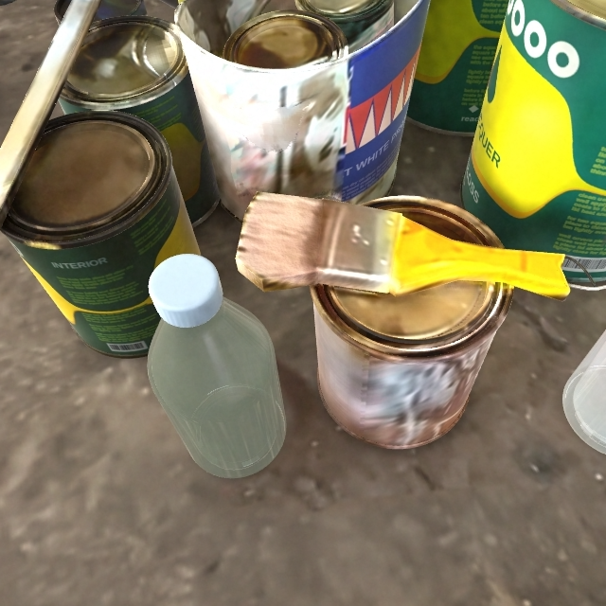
Operator: Depth estimate for the yellow paint brush at (278, 252), please. Measure in cm. Use a full sentence.
Robot: Looking through the camera, the yellow paint brush at (278, 252) is about 31.0 centimetres away.
Operator: How far off is the translucent bottle at (236, 375) from whoever took this picture? Measure in cm. Use a full sentence.
Robot: Looking through the camera, the translucent bottle at (236, 375) is about 29.4 centimetres away.
Operator: In this image, which is closer: the pale stick at (33, 107) or the spot at (438, 300)? Use a full sentence.
Robot: Checking the pale stick at (33, 107) against the spot at (438, 300), the one with less depth is the spot at (438, 300).
Operator: If I drew a straight line from the pale stick at (33, 107) to the translucent bottle at (236, 375), how long would it be? Measure in cm. Use a full sentence.
Robot: The estimated distance from the translucent bottle at (236, 375) to the pale stick at (33, 107) is 21.6 centimetres.
